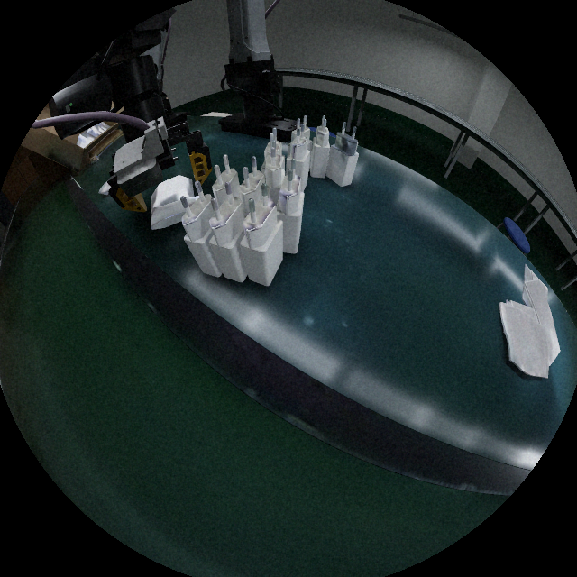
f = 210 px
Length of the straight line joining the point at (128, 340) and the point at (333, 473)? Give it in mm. 220 mm
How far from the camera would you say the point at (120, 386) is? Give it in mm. 139 mm
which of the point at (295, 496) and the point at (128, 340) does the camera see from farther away the point at (128, 340)
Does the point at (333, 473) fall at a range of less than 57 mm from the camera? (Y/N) N
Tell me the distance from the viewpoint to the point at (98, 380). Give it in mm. 138 mm
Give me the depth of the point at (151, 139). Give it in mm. 115 mm
